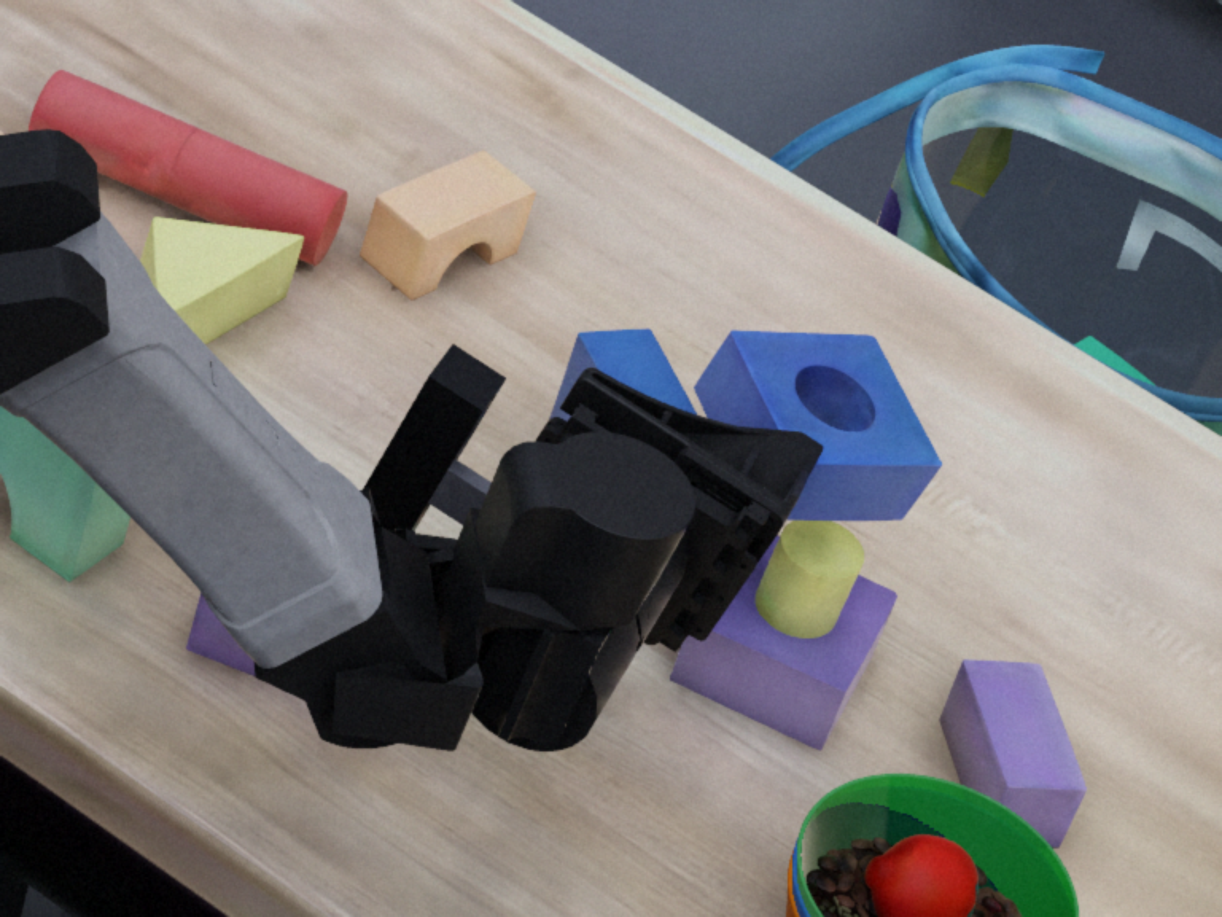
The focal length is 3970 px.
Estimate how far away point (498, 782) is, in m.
1.683
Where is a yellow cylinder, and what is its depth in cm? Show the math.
Location: (796, 605)
Endpoints: (770, 559), (847, 595)
Size in pixels = √((847 - 770)² + (595 - 559)²) = 85 px
Real size ≈ 3.7 cm
Distance = focal length × real size / size in pixels = 3970 × 3.7 / 85 = 172.8 cm
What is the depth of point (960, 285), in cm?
203.4
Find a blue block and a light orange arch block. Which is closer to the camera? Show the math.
Blue block: at (896, 451), depth ≈ 167.2 cm
Light orange arch block: at (412, 260), depth ≈ 189.5 cm
Depths: 167.2 < 189.5
Closer: blue block
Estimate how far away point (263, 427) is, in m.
1.422
